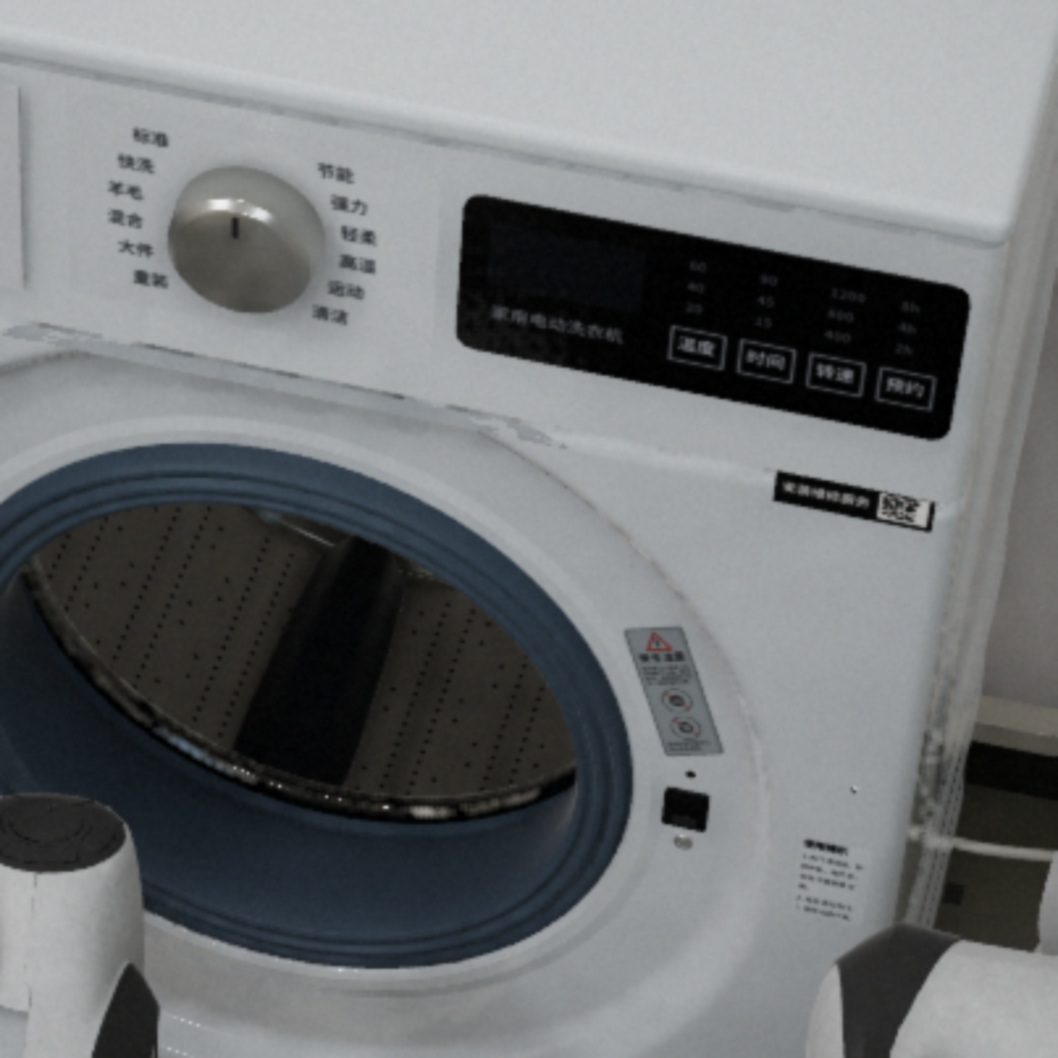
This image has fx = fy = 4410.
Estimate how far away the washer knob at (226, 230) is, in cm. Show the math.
Actual size: about 6.4 cm
Edge pixels: (176, 205), (314, 274)
Apparent size = sqrt((314 - 176)^2 + (274 - 205)^2) = 154 px
Depth = focal length * actual size / apparent size = 4410 * 6.4 / 154 = 183.3 cm
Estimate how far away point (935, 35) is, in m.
1.813
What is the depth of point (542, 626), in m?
1.962
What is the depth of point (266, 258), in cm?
181.7
